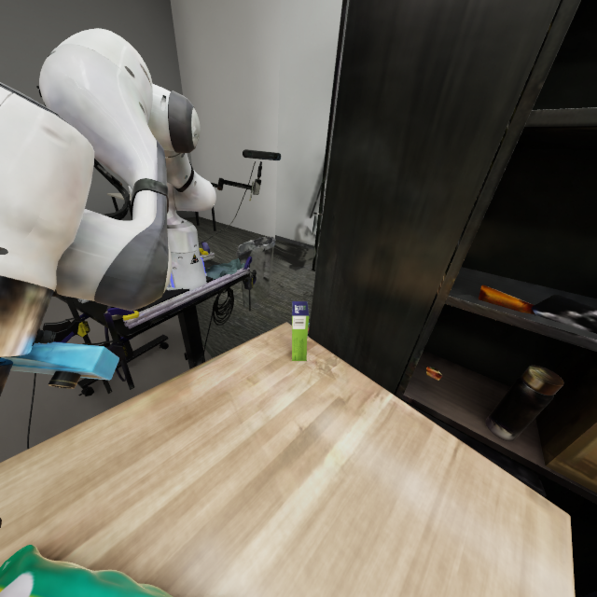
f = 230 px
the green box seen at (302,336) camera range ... 49.2 centimetres
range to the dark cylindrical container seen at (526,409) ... 58.4 centimetres
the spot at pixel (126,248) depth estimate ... 23.4 centimetres
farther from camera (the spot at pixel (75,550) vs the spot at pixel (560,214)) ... the spot at pixel (560,214)
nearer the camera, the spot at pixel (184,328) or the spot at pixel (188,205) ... the spot at pixel (188,205)
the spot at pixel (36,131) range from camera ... 14.6 centimetres
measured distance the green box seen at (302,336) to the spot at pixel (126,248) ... 34.6 centimetres
